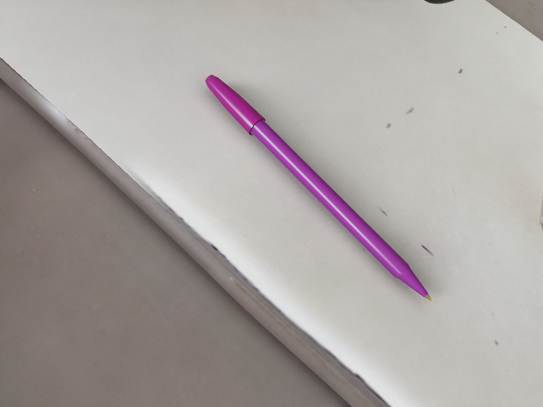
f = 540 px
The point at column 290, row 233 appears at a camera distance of 236 millimeters.
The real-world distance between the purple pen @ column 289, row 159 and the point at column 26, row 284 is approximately 124 millimeters.
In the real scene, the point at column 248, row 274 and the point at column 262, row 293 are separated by 9 millimeters, point to point.
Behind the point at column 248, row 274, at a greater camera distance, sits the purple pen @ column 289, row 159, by 41 millimeters.
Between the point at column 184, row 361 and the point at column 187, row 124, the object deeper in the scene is the point at column 187, row 124.
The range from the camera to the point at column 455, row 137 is 343 millimeters.
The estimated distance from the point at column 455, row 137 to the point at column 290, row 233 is 162 millimeters.
